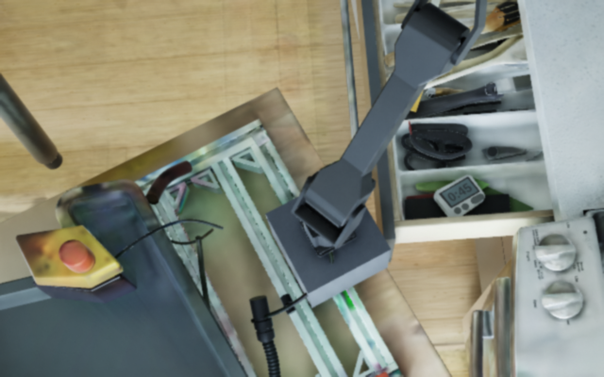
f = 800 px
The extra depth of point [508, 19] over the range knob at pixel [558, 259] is 0.28 metres.
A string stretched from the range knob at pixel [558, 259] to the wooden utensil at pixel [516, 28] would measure 0.46 metres.
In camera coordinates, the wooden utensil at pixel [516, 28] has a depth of 1.41 metres.
